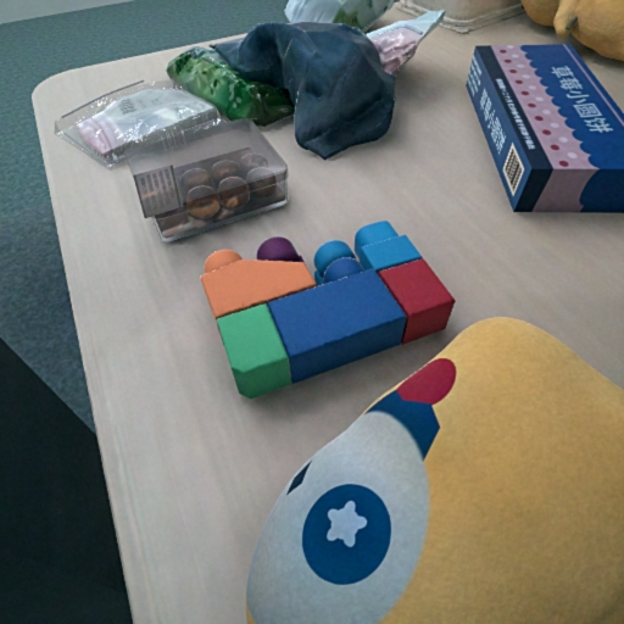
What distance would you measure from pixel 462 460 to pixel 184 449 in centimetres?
15.5

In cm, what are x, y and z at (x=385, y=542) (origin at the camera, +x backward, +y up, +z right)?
(-12.8, -6.6, 2.1)

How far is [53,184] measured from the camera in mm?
389

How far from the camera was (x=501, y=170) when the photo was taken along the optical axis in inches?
14.90

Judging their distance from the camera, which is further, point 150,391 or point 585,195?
point 585,195

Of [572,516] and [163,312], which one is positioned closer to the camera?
[572,516]

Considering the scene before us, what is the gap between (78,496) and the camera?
354 mm

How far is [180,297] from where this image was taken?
306mm

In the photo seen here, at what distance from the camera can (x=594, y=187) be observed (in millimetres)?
332

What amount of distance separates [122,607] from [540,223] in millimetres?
495

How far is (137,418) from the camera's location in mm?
251

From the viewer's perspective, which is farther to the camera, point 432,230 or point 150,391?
point 432,230

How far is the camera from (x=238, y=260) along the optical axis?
0.948 ft

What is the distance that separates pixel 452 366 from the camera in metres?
0.168

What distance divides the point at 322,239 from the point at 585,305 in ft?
0.605

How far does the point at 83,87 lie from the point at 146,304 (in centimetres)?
34.7

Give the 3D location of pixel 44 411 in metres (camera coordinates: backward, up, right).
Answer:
(-0.343, -0.076, -0.205)
